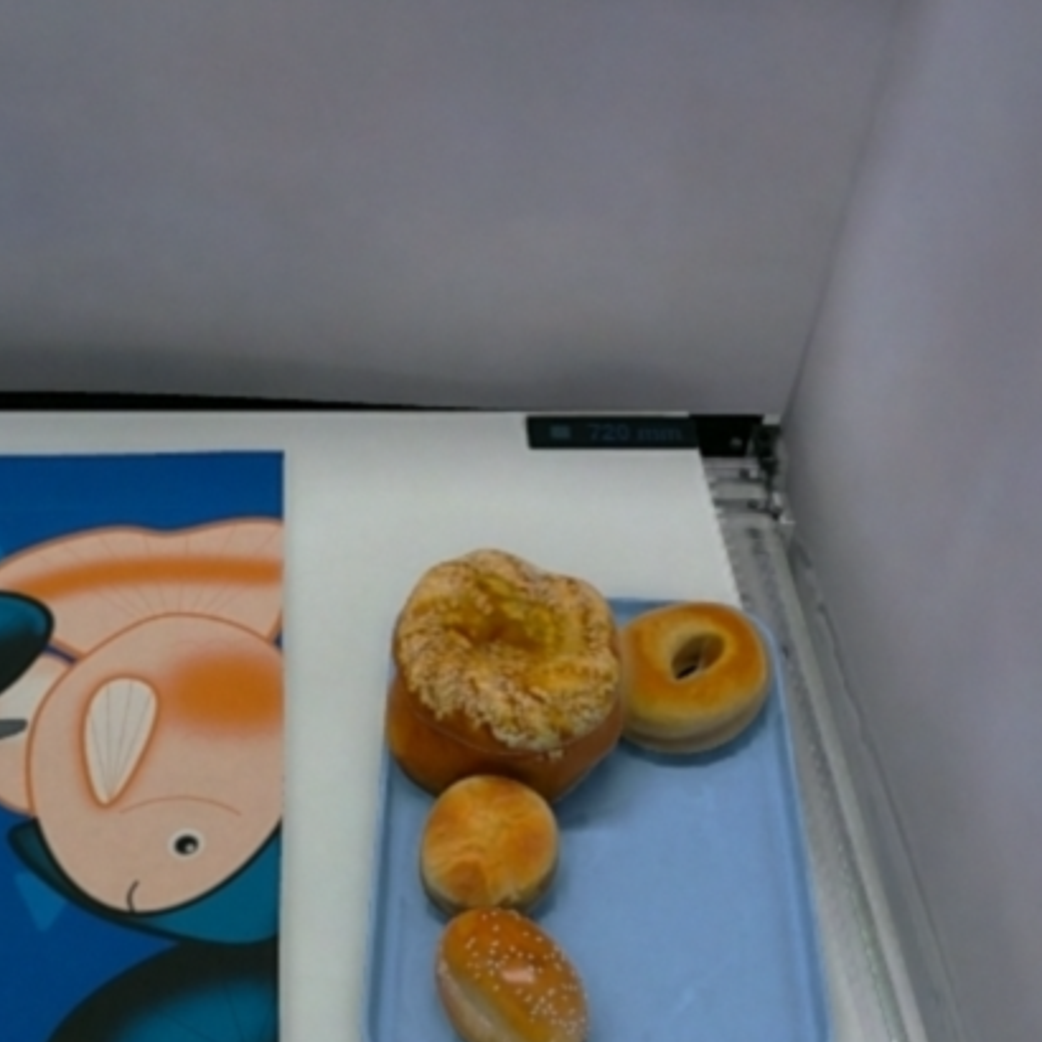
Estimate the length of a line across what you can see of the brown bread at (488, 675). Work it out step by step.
Actual size ≈ 11.3 cm
Edges: (394, 671), (619, 681)
Apparent size = √((619 - 394)² + (681 - 671)²) = 225 px
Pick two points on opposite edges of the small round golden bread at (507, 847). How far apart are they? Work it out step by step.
Actual size ≈ 6.7 cm
Edges: (419, 847), (558, 847)
Apparent size = 558 - 419 = 139 px
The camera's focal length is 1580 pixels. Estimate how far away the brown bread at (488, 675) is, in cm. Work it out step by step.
Distance from the camera = focal length × actual size / apparent size = 1580 × 11.3 / 225 = 79.4 cm
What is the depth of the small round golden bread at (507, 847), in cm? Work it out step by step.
Distance from the camera = focal length × actual size / apparent size = 1580 × 6.7 / 139 = 76.2 cm
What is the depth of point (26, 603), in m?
0.879
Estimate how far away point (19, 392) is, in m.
1.038
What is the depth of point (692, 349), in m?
1.056
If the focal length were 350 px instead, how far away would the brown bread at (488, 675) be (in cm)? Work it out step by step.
Distance from the camera = focal length × actual size / apparent size = 350 × 11.3 / 225 = 17.6 cm
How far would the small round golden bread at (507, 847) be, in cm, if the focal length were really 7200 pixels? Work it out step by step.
Distance from the camera = focal length × actual size / apparent size = 7200 × 6.7 / 139 = 347.1 cm
